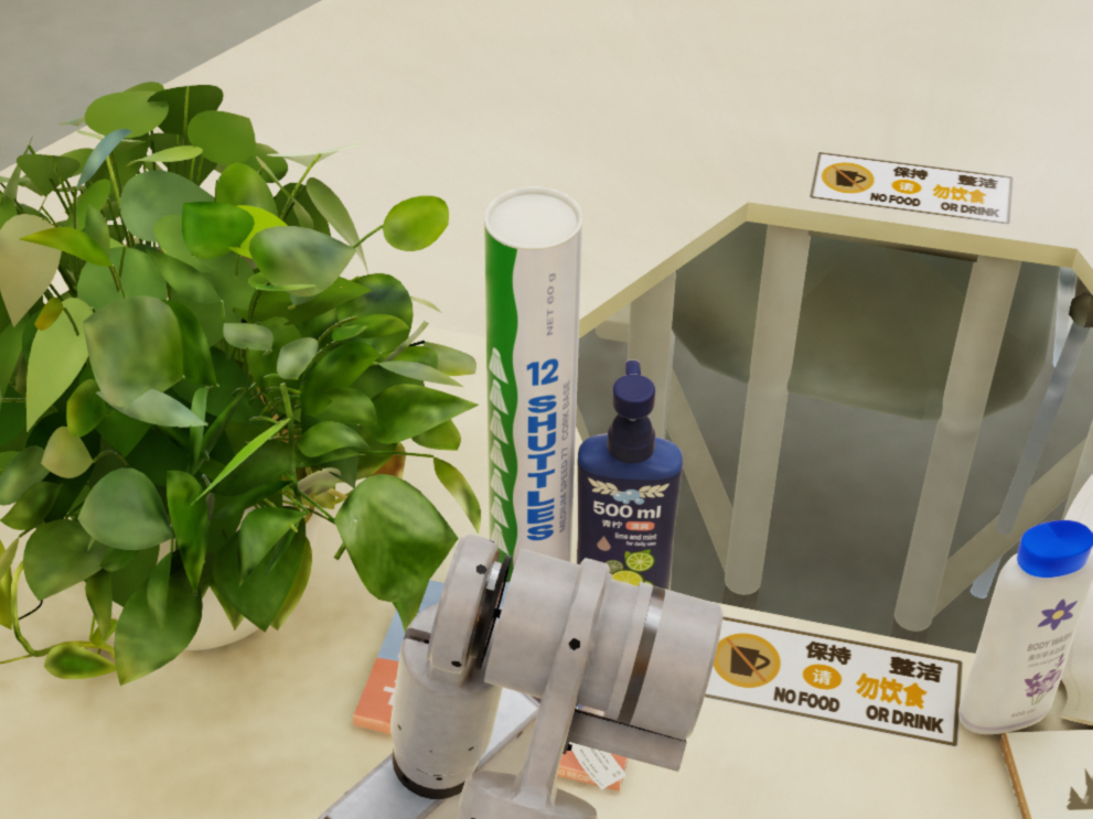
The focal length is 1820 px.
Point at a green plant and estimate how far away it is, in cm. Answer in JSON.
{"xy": [121, 435], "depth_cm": 125.6}
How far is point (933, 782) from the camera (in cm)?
135.6
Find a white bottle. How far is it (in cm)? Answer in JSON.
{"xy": [1006, 664], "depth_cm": 131.9}
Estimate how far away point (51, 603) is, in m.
1.523
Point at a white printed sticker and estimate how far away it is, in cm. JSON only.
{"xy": [891, 708], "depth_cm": 140.5}
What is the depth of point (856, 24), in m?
2.086
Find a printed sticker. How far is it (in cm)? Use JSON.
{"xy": [936, 181], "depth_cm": 187.1}
